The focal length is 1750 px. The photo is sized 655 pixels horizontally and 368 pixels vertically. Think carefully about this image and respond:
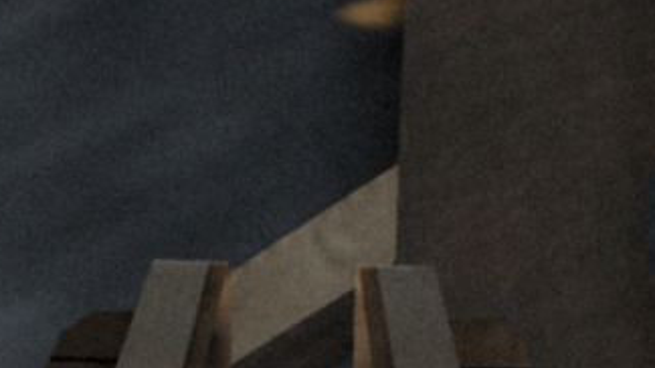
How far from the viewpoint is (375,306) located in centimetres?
14.5

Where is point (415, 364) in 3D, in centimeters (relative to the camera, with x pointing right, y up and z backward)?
(0.7, -1.4, -13.4)

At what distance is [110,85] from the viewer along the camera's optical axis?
0.250 meters

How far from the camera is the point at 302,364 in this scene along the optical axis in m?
0.284

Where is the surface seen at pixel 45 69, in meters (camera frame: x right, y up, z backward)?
(-0.040, 0.016, -0.249)

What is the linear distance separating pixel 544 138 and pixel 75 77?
0.067m

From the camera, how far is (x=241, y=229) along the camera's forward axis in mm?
264

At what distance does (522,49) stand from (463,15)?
1.1 cm

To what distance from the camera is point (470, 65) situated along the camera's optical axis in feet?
0.794

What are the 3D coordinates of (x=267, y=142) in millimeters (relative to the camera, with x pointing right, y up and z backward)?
(-9, 6, -255)

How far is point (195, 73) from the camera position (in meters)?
0.249

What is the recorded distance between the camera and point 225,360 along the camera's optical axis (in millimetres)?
154

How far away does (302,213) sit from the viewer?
262mm

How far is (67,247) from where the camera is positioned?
0.872 feet
